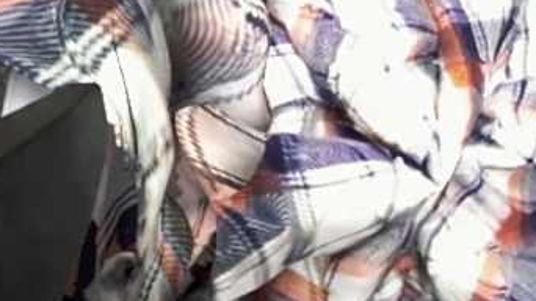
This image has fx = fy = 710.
(1) Does the plaid shirt at (298, 166) lie left or right of the jaws?
Solution: Left, as far as I can tell.
(2) How much more forward travel do the fingers need to be level with the plaid shirt at (298, 166) (centimetres)?
Solution: Still 17.8cm.
(3) How far does the spot at (420, 149) sit to either side of the jaws (centimetres)?
Solution: Best guess: 4.6cm to the right.
(4) Fingertips to the spot at (348, 182), what's the distance (centimetres)?
Solution: 21.9cm, roughly.
(5) From the wrist cam's point of view, where is the spot at (329, 159) relative to the gripper's aim, horizontally and vertically (centimetres)?
Solution: 0.1cm to the left and 13.0cm down to line up with the spot at (329, 159).
(6) Homework: given the wrist camera view, must the robot's hand move up or down to point directly at the plaid shirt at (298, 166)?
Solution: Down, as the camera sees it.
